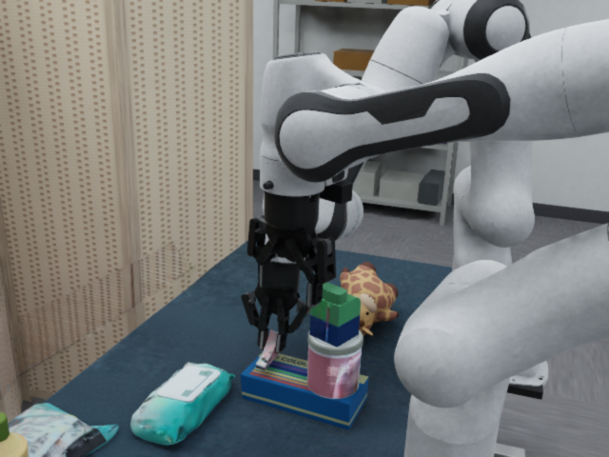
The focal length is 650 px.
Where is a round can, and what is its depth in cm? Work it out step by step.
Location: (329, 382)
Edge pixels: (307, 371), (359, 374)
Size in pixels = √((359 - 307)² + (374 - 371)²) = 52 px
Real size ≈ 9.0 cm
Depth = focal length · real size / size in pixels = 650 · 9.0 / 52 = 112.5 cm
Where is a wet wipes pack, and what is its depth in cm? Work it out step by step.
Location: (162, 423)
Edge pixels: (145, 439), (217, 367)
Size in pixels = √((217 - 145)² + (439 - 367)²) = 102 px
Real size ≈ 17.9 cm
Depth = focal length · real size / size in pixels = 650 · 17.9 / 102 = 114.1 cm
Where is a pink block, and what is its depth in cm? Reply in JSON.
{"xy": [264, 360], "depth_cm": 117.8}
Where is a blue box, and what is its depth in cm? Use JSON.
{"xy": [284, 393], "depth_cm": 115.4}
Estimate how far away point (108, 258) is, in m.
2.089
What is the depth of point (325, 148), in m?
0.695
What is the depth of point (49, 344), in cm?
226.8
